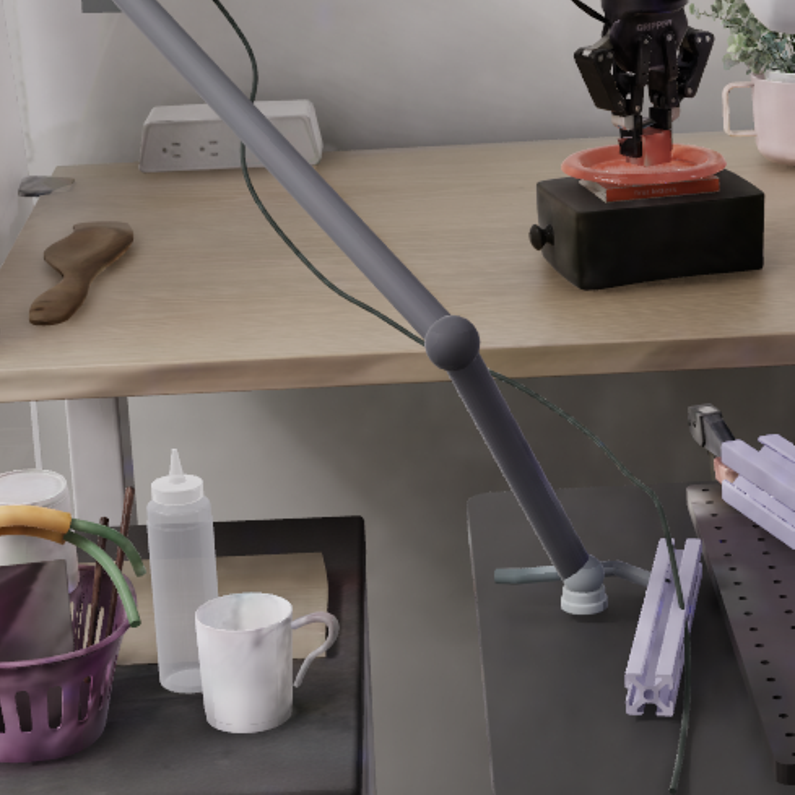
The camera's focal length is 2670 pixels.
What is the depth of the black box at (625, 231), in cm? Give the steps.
Physical size ≈ 19.9 cm
Edges: (528, 236), (763, 224)
Size in the image = √((763 − 528)² + (236 − 224)²) = 235 px
Depth = focal length × physical size ÷ size in the image = 2670 × 19.9 ÷ 235 = 226.1 cm
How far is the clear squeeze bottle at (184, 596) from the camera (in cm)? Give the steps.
Physical size ≈ 19.0 cm
Edges: (174, 449), (192, 692)
Size in the image = √((192 − 174)² + (692 − 449)²) = 244 px
Depth = focal length × physical size ÷ size in the image = 2670 × 19.0 ÷ 244 = 207.9 cm
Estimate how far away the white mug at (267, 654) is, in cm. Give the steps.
Physical size ≈ 10.2 cm
Edges: (267, 593), (267, 729)
Size in the image = 729 − 593 = 136 px
Depth = focal length × physical size ÷ size in the image = 2670 × 10.2 ÷ 136 = 200.2 cm
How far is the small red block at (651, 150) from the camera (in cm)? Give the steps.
Physical size ≈ 3.5 cm
Edges: (645, 167), (660, 130)
Size in the image = √((660 − 645)² + (167 − 130)²) = 40 px
Depth = focal length × physical size ÷ size in the image = 2670 × 3.5 ÷ 40 = 233.6 cm
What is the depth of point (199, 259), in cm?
243.7
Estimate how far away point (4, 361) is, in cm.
216.3
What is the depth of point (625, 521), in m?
1.881
